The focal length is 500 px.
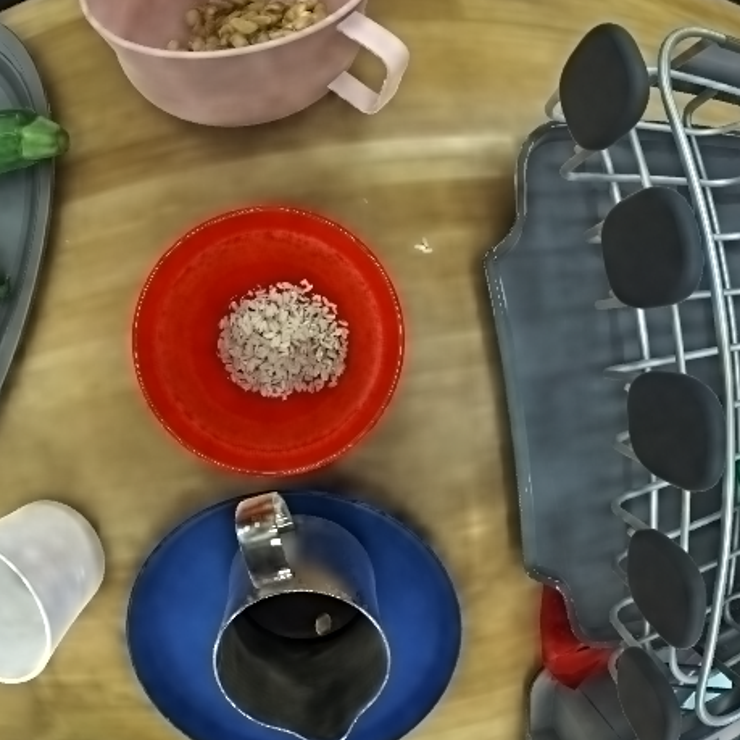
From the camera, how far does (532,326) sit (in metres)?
0.24

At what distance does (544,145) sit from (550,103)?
5.2cm

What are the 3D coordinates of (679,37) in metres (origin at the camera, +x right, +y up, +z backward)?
(0.125, 0.136, -0.144)

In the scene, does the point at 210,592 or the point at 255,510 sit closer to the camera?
the point at 255,510

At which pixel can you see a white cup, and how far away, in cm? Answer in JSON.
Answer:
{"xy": [4, 577], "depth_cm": 20.6}

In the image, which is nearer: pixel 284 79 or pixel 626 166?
pixel 284 79

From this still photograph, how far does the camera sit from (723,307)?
0.15 m

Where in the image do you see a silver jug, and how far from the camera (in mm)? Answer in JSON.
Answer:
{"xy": [316, 573], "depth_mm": 178}

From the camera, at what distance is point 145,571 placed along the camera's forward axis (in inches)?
8.63

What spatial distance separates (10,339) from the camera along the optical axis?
0.700ft

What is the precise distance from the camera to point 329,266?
8.79 inches

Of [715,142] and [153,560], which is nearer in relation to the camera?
[153,560]

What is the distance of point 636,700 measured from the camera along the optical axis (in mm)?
164

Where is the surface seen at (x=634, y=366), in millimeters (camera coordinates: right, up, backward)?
(125, 5, -215)

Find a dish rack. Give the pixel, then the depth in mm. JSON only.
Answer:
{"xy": [690, 273], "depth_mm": 127}

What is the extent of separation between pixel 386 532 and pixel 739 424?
21.4cm

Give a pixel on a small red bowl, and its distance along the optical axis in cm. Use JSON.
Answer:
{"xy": [189, 308], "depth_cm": 21.9}

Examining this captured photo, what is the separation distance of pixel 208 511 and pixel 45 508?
0.09m

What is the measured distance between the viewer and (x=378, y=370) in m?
0.21

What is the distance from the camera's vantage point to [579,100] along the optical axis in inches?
6.28

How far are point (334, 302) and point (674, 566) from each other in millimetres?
184
